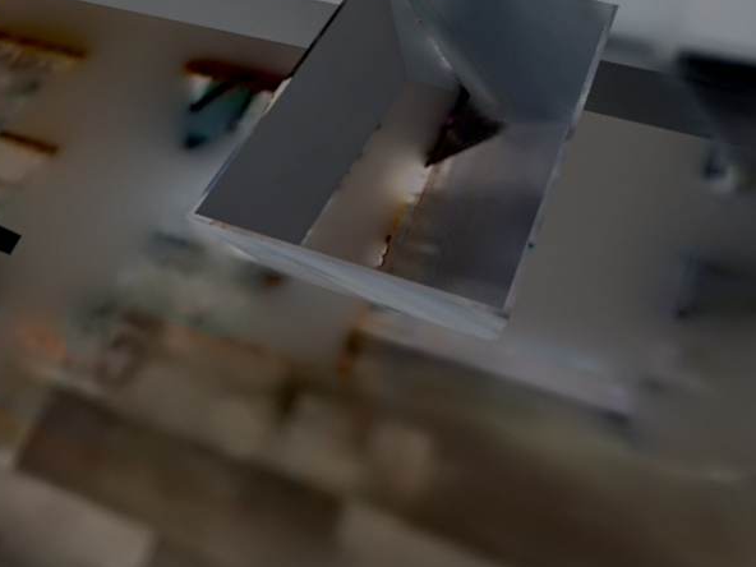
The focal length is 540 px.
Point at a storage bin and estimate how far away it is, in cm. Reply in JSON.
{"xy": [438, 156], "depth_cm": 72.5}
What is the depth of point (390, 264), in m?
0.678
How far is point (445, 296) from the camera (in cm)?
46.3
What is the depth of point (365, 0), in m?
0.616
